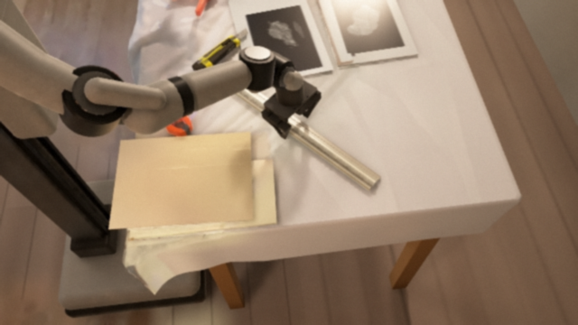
### From the camera's point of view, is the white tablecloth at x=451, y=153 or the surface at x=562, y=89 farther away?
surface at x=562, y=89

### From the camera's point of view, is the cream board at x=266, y=216 or the surface at x=7, y=160 farther away?
surface at x=7, y=160

### From the camera's point of view, is the surface at x=451, y=169 or the surface at x=393, y=37 farther away?
surface at x=393, y=37

### What's the distance between the white tablecloth at x=451, y=153 and the cream board at x=266, y=216 (cm)? Roughly is fine.
42

### Estimate how far from the lens the beige board at x=181, y=176 is. (in cm) Roughly is fine.
100

### distance from camera to the surface at x=346, y=155 (cm)? Roughly is fine.
103

